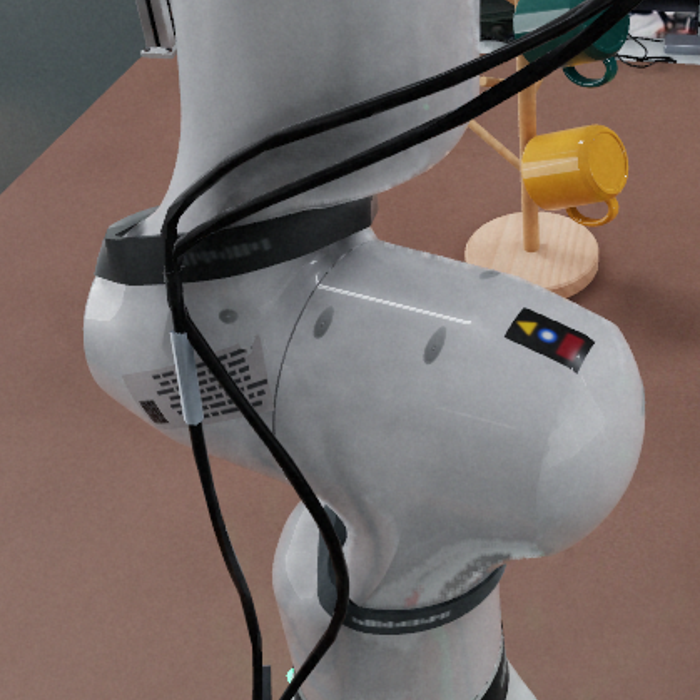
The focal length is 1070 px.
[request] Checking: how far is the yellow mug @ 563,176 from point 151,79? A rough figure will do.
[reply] ~78 cm
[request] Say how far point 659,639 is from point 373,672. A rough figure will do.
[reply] ~31 cm
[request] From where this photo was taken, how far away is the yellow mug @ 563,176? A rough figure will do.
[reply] ~92 cm
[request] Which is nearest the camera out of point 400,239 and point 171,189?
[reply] point 171,189
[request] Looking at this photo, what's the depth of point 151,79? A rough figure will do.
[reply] ~150 cm
